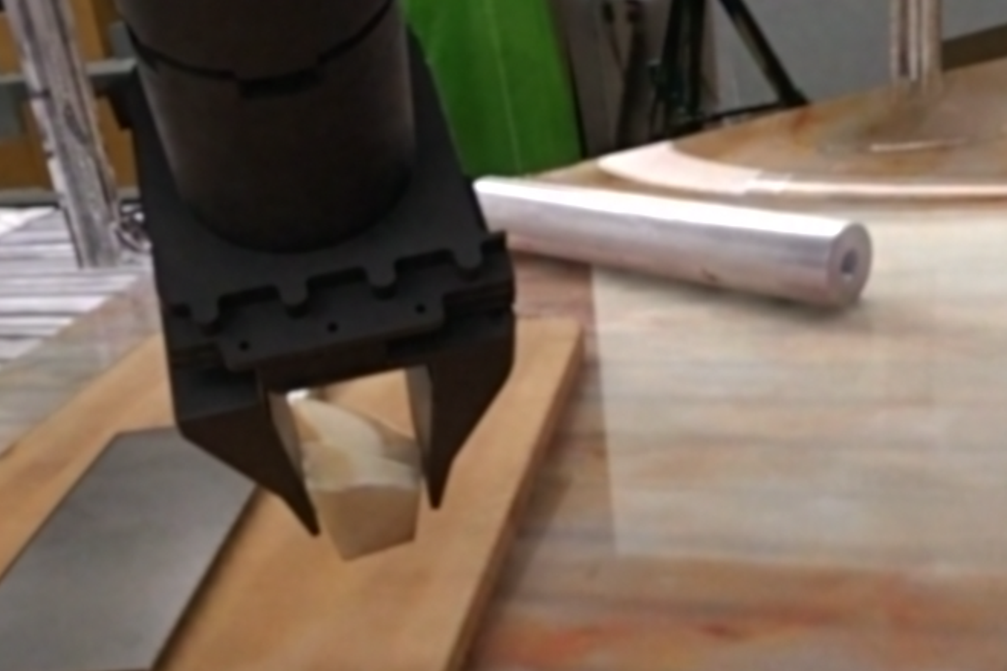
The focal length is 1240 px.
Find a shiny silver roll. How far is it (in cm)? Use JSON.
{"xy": [798, 260], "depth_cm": 59.9}
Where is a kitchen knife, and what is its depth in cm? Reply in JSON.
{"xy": [77, 592], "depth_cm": 41.7}
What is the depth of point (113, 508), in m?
0.47
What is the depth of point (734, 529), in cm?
43.5
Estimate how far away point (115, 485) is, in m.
0.49
